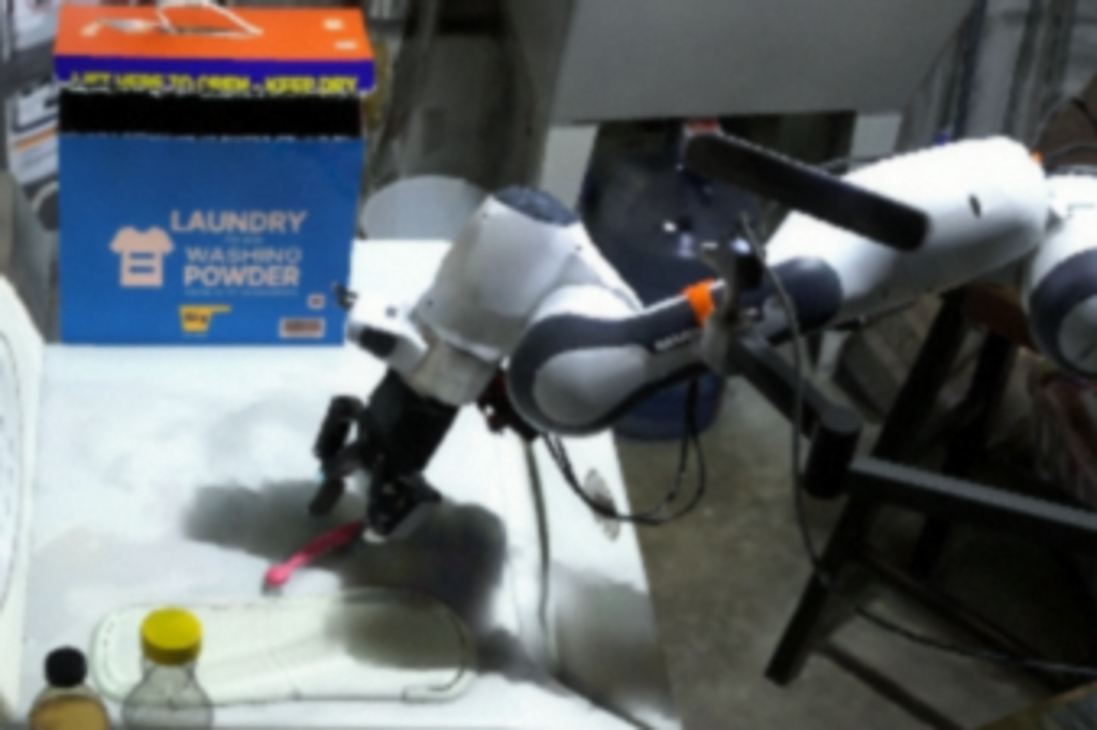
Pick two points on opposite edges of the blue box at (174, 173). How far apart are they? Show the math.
Real span ≈ 27.1 cm
Opposite edges: (59, 173), (359, 173)
Span in the image = 359 - 59 = 300 px
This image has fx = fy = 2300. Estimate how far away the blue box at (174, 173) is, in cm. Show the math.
Distance = focal length × real span / span in the image = 2300 × 27.1 / 300 = 207.8 cm
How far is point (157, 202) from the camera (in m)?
2.100
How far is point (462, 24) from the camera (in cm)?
358.6
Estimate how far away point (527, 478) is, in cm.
216.3
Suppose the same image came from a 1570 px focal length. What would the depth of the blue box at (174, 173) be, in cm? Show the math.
Distance = focal length × real span / span in the image = 1570 × 27.1 / 300 = 141.8 cm
